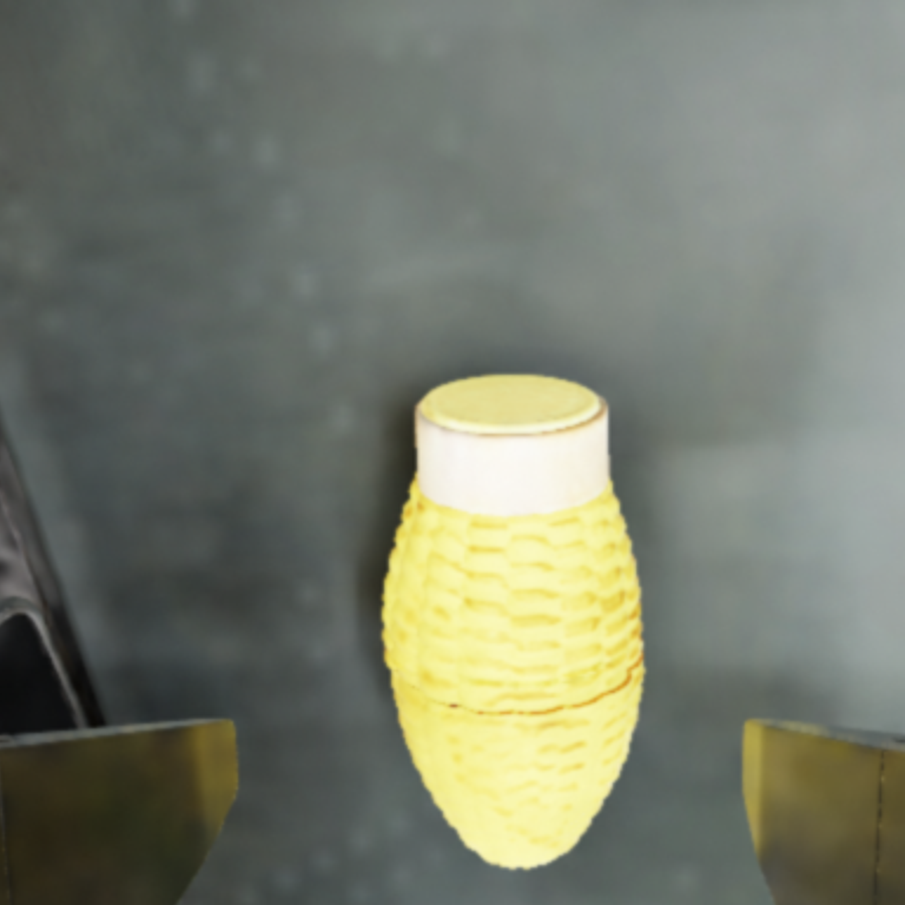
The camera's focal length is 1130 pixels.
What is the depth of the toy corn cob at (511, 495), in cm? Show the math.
True size: about 4.8 cm
Edges: (511, 375), (511, 711)
Apparent size = 711 - 375 = 336 px
Depth = focal length * true size / apparent size = 1130 * 4.8 / 336 = 16.1 cm
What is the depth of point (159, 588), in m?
0.195
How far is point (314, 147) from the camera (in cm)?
16.7
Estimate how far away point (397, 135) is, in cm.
16.5
